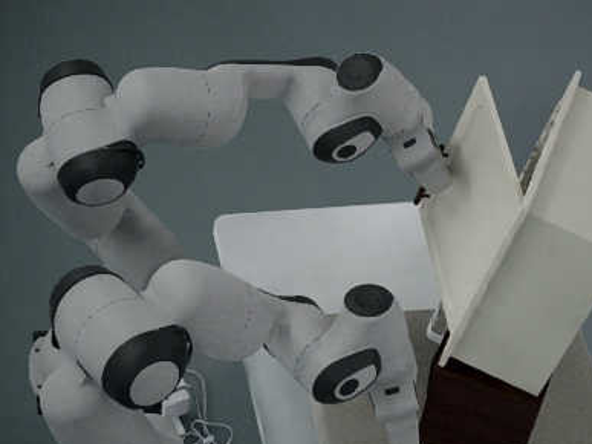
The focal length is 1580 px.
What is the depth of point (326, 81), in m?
2.407
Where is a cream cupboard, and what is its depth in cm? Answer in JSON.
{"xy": [540, 239], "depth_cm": 229.0}
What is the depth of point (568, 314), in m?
2.373
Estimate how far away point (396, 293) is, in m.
2.986
